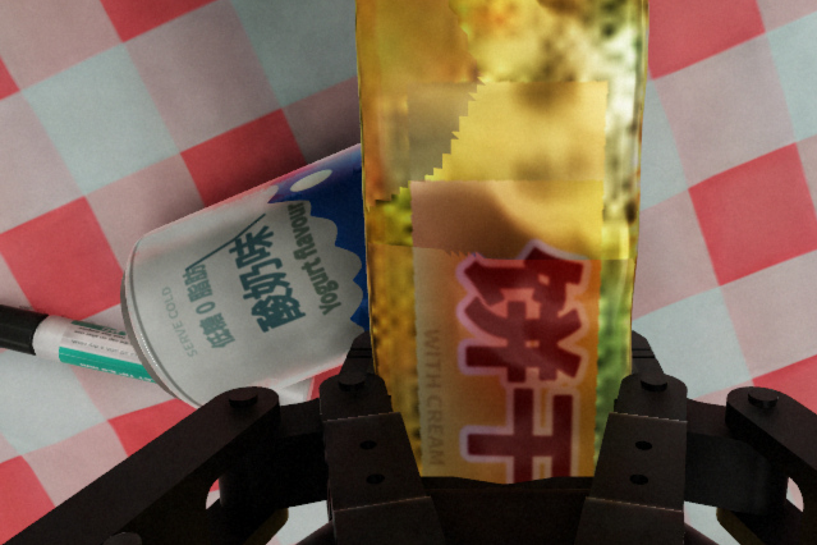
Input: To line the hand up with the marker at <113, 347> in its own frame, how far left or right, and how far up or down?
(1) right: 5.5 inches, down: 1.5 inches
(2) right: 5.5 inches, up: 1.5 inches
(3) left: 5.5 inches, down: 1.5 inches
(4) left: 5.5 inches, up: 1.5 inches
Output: (3) left: 5.5 inches, down: 1.5 inches
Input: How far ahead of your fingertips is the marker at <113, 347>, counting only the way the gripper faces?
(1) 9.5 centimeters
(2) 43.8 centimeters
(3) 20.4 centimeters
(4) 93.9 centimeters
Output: (1) 9.5 centimeters
